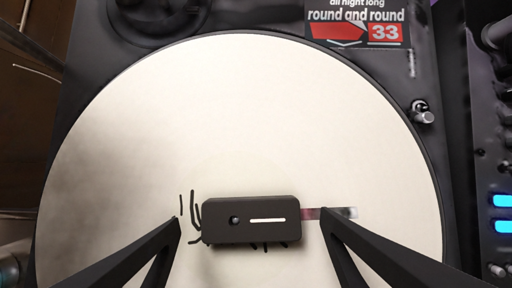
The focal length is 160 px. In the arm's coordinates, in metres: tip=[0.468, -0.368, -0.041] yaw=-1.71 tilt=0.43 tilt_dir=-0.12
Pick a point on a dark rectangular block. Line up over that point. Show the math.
Dark rectangular block: pixel (259, 221)
Going straight down, the gripper lands at: (250, 215)
Gap right in the image ≈ 0.006 m
Gap up in the image ≈ -0.004 m
Image right, in the arm's axes = (cos(yaw), sin(yaw)) = (cos(-1.71), sin(-1.71)) = (-0.139, -0.990)
Image up, in the arm's axes = (-sin(yaw), cos(yaw)) = (0.990, -0.139)
Move = gap right × image right + gap up × image up = 0.006 × (-0.139, -0.990) + (-0.004) × (0.990, -0.139) = (-0.005, -0.005) m
New position = tip + move = (0.468, -0.368) + (-0.005, -0.005) = (0.463, -0.373) m
Length of the move = √((-0.005)² + (-0.005)²) = 0.007 m
Already lined up (within 0.02 m)? 0.007 < 0.02, so yes
